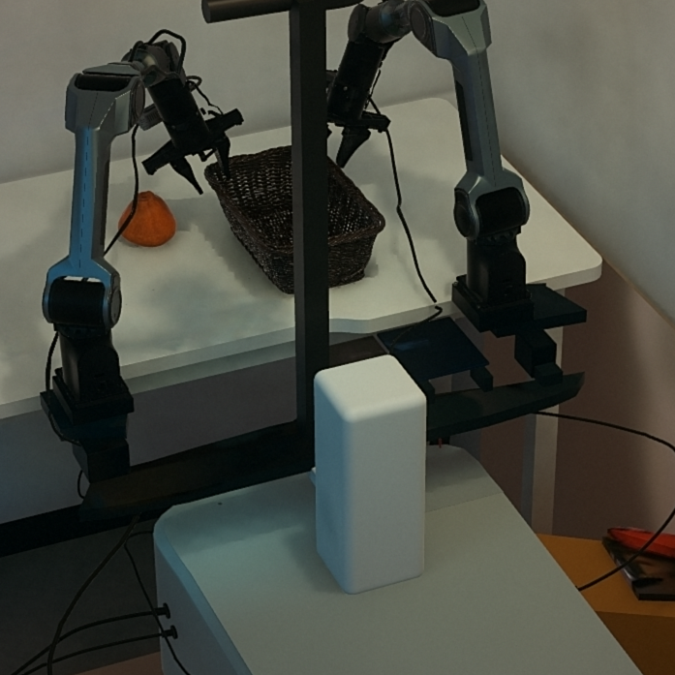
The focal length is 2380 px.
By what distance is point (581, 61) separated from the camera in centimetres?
366.8

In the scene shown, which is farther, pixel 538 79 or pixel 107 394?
pixel 538 79

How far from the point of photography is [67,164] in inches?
152.21

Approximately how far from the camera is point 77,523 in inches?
167.18

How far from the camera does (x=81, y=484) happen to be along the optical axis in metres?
4.212

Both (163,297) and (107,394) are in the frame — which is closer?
(107,394)

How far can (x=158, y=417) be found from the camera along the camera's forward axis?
4.202 metres

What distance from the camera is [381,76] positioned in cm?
401.7

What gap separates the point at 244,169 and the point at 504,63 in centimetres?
52.2

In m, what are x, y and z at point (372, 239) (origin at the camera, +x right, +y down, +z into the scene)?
(0.051, -0.144, 3.510)

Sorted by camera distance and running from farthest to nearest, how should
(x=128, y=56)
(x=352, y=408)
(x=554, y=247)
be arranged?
(x=554, y=247) → (x=128, y=56) → (x=352, y=408)

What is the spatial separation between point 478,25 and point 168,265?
626 mm

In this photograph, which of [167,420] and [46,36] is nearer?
[46,36]

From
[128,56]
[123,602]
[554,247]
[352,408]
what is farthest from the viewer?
[123,602]

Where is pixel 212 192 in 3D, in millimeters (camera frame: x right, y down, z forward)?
(-199, -232, 3794)

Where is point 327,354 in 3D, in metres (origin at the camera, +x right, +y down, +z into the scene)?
(-0.013, 0.024, 3.256)

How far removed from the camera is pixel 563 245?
3648mm

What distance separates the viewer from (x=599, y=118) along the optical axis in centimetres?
364.8

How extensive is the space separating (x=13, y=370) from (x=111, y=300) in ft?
0.871

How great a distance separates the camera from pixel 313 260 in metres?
3.164

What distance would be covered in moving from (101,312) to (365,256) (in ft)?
1.675

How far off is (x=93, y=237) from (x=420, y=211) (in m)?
0.720

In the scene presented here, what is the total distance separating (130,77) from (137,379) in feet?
1.505
